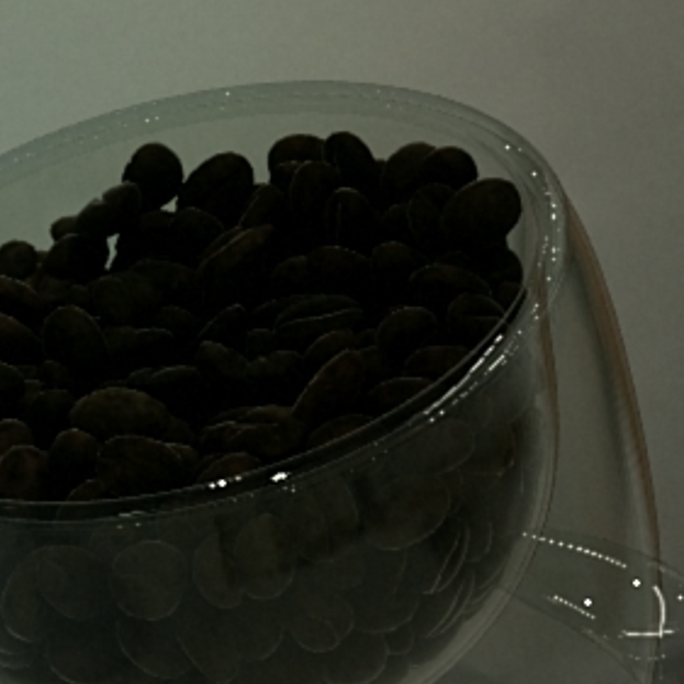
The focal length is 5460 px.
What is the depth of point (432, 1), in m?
0.808
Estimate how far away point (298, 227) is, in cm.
62.7
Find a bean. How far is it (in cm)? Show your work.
Location: (125, 405)
Endpoints: (78, 405), (169, 418)
Span in the image = √((169 - 78)² + (418 - 405)²) = 92 px
Physical span ≈ 1.0 cm
Depth = focal length · physical span / span in the image = 5460 · 1.0 / 92 = 59.3 cm
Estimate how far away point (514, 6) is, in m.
0.800
